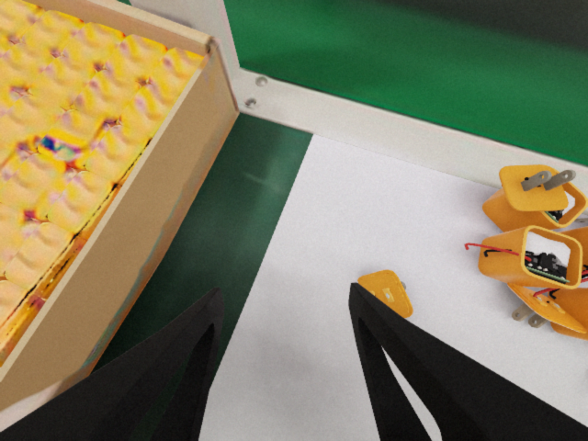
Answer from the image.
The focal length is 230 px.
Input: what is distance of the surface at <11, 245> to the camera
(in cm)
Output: 11 centimetres
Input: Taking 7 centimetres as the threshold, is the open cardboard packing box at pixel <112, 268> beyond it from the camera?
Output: yes
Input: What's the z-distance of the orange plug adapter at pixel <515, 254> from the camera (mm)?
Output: 135 millimetres
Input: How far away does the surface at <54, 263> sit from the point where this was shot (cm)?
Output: 11 centimetres
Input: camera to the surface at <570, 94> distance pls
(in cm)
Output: 22 centimetres
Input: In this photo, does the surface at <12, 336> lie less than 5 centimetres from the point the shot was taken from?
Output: no
